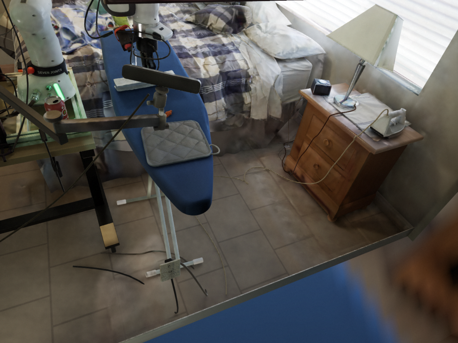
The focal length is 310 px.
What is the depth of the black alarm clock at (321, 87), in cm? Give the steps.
True size ≈ 12.5 cm
Edge pixels: (311, 86), (331, 89)
Apparent size = √((331 − 311)² + (89 − 86)²) = 20 px
Distance = focal length × true size ÷ apparent size = 310 × 12.5 ÷ 20 = 193.8 cm
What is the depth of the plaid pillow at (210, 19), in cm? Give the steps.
True size ≈ 51.0 cm
Edge pixels: (186, 18), (251, 21)
Apparent size = √((251 − 186)² + (21 − 18)²) = 65 px
Distance = focal length × true size ÷ apparent size = 310 × 51.0 ÷ 65 = 243.2 cm
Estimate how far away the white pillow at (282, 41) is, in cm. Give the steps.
True size ≈ 50.6 cm
Edge pixels: (248, 27), (313, 55)
Apparent size = √((313 − 248)² + (55 − 27)²) = 71 px
Distance = focal length × true size ÷ apparent size = 310 × 50.6 ÷ 71 = 220.9 cm
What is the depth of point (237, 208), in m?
2.077
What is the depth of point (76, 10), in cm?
221.6
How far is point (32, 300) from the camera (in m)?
1.518
